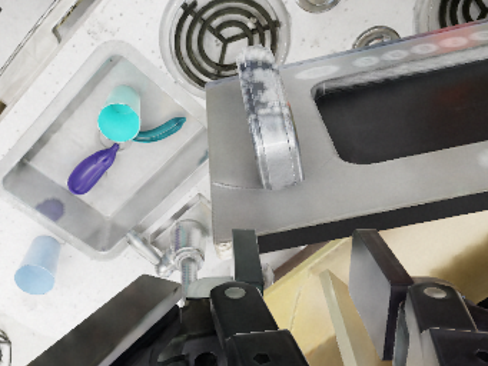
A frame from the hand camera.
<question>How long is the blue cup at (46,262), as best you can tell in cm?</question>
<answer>7.4 centimetres</answer>
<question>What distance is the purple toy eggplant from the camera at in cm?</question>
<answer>71.0 centimetres</answer>
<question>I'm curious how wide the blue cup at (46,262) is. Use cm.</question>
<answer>4.3 centimetres</answer>
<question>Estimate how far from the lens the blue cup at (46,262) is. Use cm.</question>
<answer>66.8 centimetres</answer>
